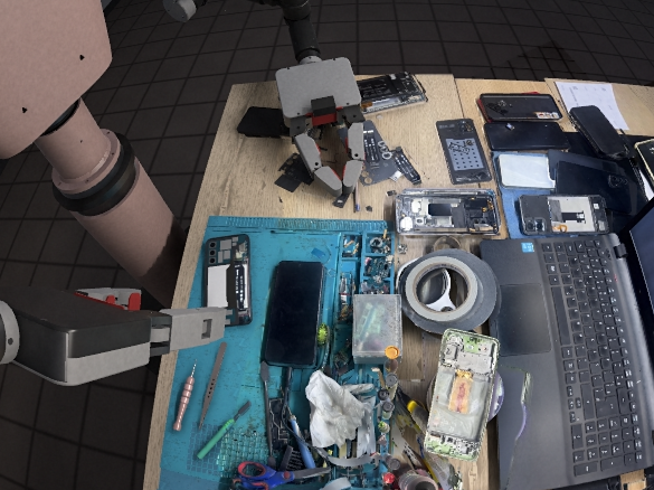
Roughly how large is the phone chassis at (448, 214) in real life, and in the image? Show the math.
Real size ≈ 16.6 cm
Endpoints: (396, 214), (496, 214)
Size in pixels = 496 - 396 = 100 px
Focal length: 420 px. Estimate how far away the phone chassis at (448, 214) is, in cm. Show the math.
Depth = focal length × real size / size in pixels = 420 × 16.6 / 100 = 69.7 cm
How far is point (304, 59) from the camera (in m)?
0.770
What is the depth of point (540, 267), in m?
0.597
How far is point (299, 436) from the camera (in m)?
0.481
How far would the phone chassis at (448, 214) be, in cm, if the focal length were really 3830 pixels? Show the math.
Depth = focal length × real size / size in pixels = 3830 × 16.6 / 100 = 635.8 cm
